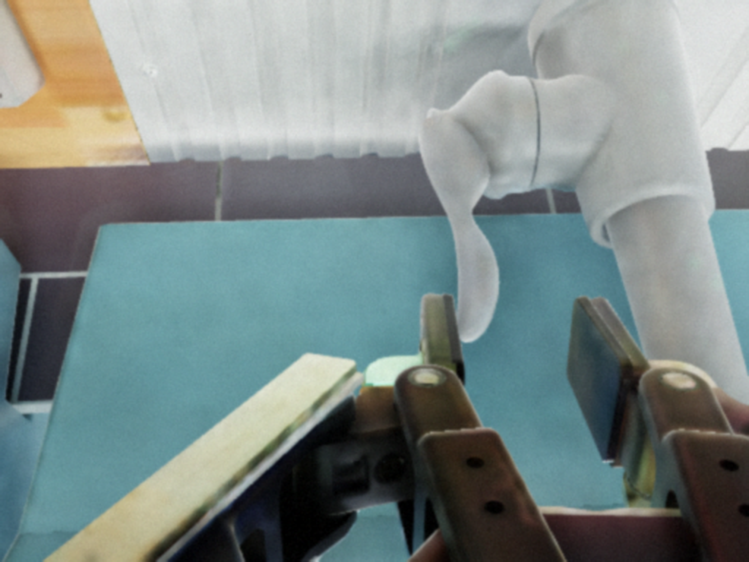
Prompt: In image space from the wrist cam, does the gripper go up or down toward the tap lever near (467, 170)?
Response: up

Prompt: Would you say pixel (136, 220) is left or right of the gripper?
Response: left

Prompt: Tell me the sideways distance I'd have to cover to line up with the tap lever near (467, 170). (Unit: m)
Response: 0.007 meters to the left

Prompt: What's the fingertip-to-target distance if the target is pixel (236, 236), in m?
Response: 0.104 meters

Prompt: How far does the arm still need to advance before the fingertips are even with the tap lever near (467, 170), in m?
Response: 0.042 meters

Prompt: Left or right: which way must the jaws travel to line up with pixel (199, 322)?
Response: left

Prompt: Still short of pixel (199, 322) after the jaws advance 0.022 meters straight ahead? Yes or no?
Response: yes

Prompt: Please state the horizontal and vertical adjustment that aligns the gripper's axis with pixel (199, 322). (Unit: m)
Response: 0.085 meters to the left; 0.020 meters down

